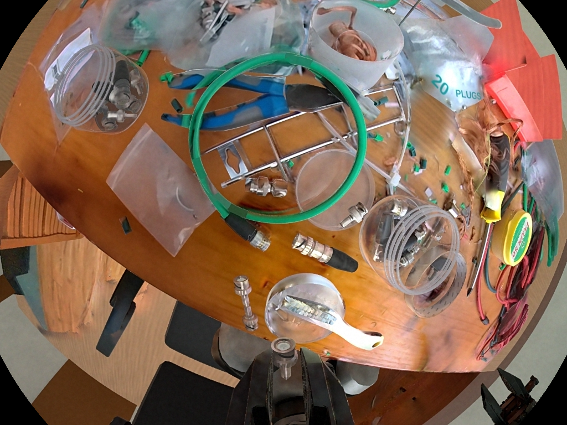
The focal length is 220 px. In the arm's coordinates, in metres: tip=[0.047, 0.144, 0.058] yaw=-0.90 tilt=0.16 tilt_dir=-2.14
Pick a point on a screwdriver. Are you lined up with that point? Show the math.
Screwdriver: pixel (501, 169)
Where the gripper would land: (279, 290)
Offset right in the picture ≈ 0.245 m
Offset up in the picture ≈ 0.120 m
Picture right, in the arm's axes = (cos(yaw), sin(yaw)) = (cos(-0.90), sin(-0.90)) = (0.622, -0.783)
Picture up, in the arm's axes = (-sin(yaw), cos(yaw)) = (0.783, 0.622)
Move = offset right × picture right + offset up × picture up = 0.245 × (0.622, -0.783) + 0.120 × (0.783, 0.622) = (0.246, -0.117) m
New position = tip + move = (0.047, 0.144) + (0.246, -0.117) = (0.293, 0.027) m
Length of the move = √(0.246² + (-0.117)²) = 0.272 m
Lined up (within 0.02 m)? 0.272 ≥ 0.02, so no
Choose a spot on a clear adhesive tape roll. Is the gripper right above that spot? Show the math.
Clear adhesive tape roll: pixel (427, 314)
Where the gripper would land: (279, 290)
Offset right in the picture ≈ 0.166 m
Offset up in the picture ≈ -0.046 m
Picture right, in the arm's axes = (cos(yaw), sin(yaw)) = (cos(-0.90), sin(-0.90)) = (0.622, -0.783)
Picture up, in the arm's axes = (-sin(yaw), cos(yaw)) = (0.783, 0.622)
Move = offset right × picture right + offset up × picture up = 0.166 × (0.622, -0.783) + (-0.046) × (0.783, 0.622) = (0.067, -0.159) m
New position = tip + move = (0.047, 0.144) + (0.067, -0.159) = (0.114, -0.015) m
Length of the move = √(0.067² + (-0.159)²) = 0.173 m
Lined up (within 0.02 m)? 0.173 ≥ 0.02, so no
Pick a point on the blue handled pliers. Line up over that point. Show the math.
Blue handled pliers: pixel (262, 106)
Where the gripper would land: (279, 290)
Offset right in the picture ≈ -0.012 m
Offset up in the picture ≈ 0.147 m
Picture right, in the arm's axes = (cos(yaw), sin(yaw)) = (cos(-0.90), sin(-0.90)) = (0.622, -0.783)
Picture up, in the arm's axes = (-sin(yaw), cos(yaw)) = (0.783, 0.622)
Move = offset right × picture right + offset up × picture up = -0.012 × (0.622, -0.783) + 0.147 × (0.783, 0.622) = (0.108, 0.101) m
New position = tip + move = (0.047, 0.144) + (0.108, 0.101) = (0.155, 0.245) m
Length of the move = √(0.108² + 0.101²) = 0.148 m
Lined up already (within 0.02 m)? 0.148 ≥ 0.02, so no
